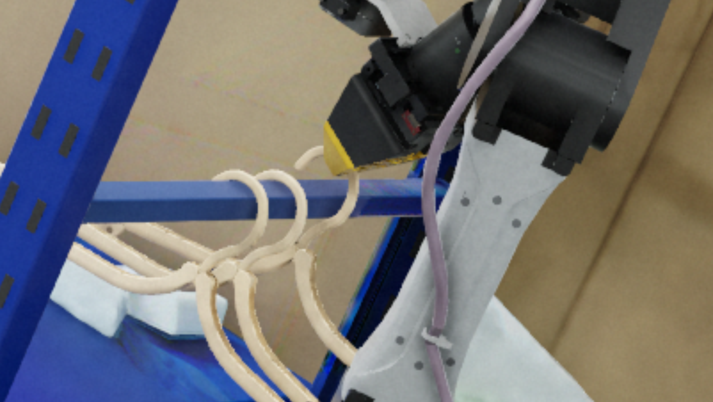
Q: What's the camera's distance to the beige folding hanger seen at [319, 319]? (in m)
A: 2.98 m.
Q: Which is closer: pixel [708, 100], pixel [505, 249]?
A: Pixel [505, 249].
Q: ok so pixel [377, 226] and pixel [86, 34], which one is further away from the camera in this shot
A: Pixel [377, 226].
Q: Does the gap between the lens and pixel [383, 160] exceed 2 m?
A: Yes.
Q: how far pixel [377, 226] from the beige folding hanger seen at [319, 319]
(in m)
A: 0.22 m.
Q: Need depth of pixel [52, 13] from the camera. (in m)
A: 3.32 m.
